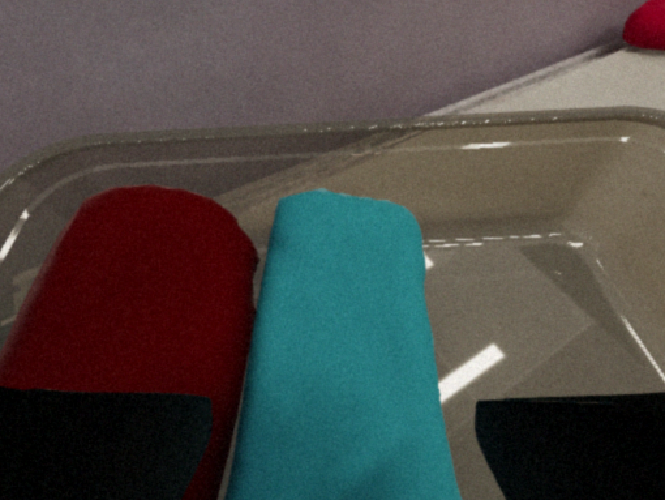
Input: up or down in the picture so the gripper points at the point at (88, 47)
Output: Up.
Input: What forward advance puts the fingertips level with the point at (110, 294)?
Output: 0.067 metres.
Input: How far do the arm's fingertips sit from the point at (403, 269)?
Output: 0.109 metres.
Input: How far do I need to slide sideways to line up with the point at (88, 47)?
Output: Left: 0.159 metres.
